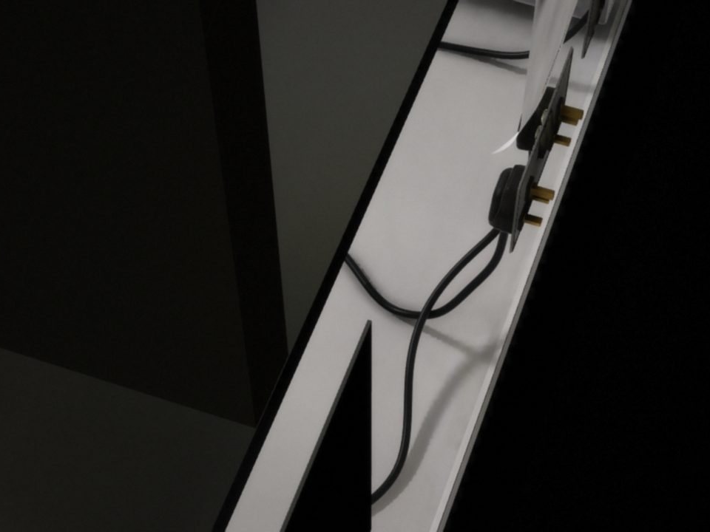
At what distance from the camera does the black power cord near (495, 261) appear?
Options: 4.3 feet | 6.8 feet
4.3 feet
Between the point at (614, 73) and the point at (543, 508), how much farther out is the latter?
Options: 3.5 feet | 6.5 feet | 1.9 feet | 1.1 feet
1.9 feet
Who is nearer to the camera, the point at (208, 513) or the wall socket near (595, 12)?
Options: the wall socket near (595, 12) | the point at (208, 513)
the point at (208, 513)
Is the point at (395, 178) set back farther from the camera than the point at (560, 378)?
Options: Yes | No
No
